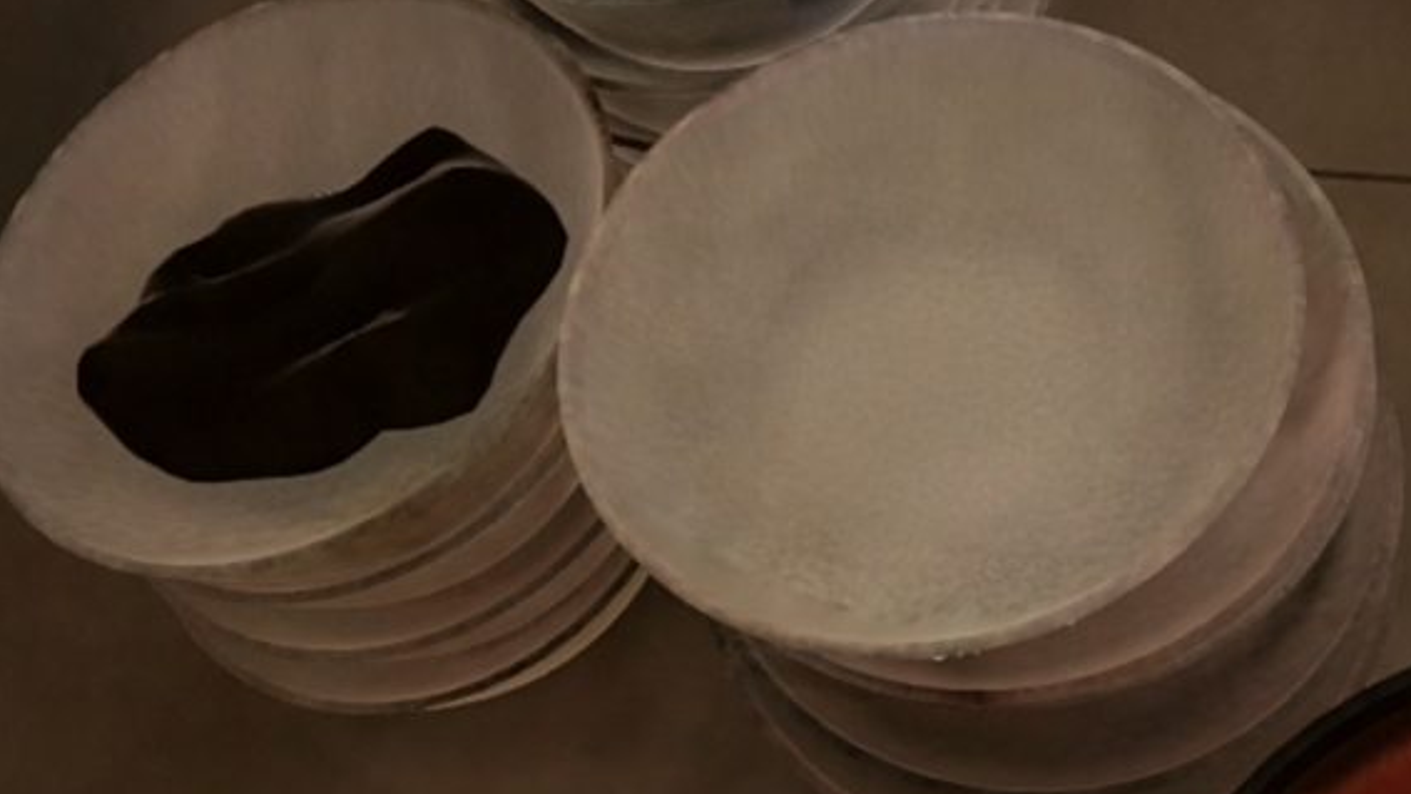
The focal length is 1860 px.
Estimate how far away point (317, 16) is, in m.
0.393
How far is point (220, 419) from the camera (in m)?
0.358
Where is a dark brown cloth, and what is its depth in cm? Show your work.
Pixel: (302, 319)
Edge pixels: (102, 421), (562, 221)
Apparent size = sqrt((562 - 102)^2 + (421 - 221)^2) = 502 px
Actual size ≈ 9.7 cm
Depth = focal length * actual size / apparent size = 1860 * 9.7 / 502 = 35.9 cm
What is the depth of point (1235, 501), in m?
0.317
